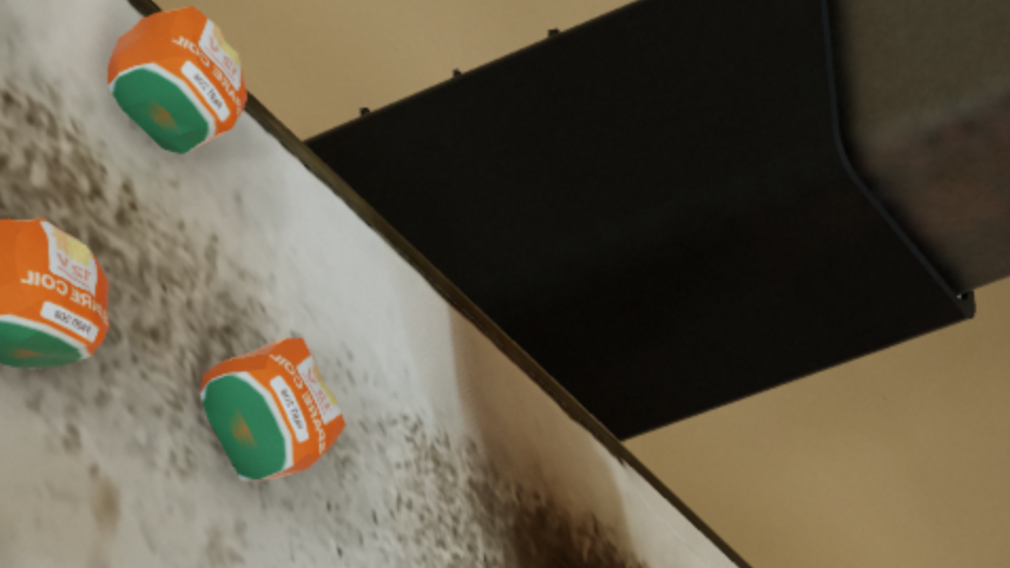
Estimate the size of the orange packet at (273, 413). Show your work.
True size: about 3.4 cm
Endpoints: (244, 355), (302, 470)
Size in pixels = sqrt((302 - 244)^2 + (470 - 355)^2) = 129 px
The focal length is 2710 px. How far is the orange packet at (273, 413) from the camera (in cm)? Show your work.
Depth = focal length * true size / size in pixels = 2710 * 3.4 / 129 = 71.4 cm
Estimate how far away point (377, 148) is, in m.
1.24
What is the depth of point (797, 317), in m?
1.19
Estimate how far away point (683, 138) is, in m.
1.14
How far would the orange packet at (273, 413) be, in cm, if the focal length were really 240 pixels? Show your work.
Depth = focal length * true size / size in pixels = 240 * 3.4 / 129 = 6.3 cm
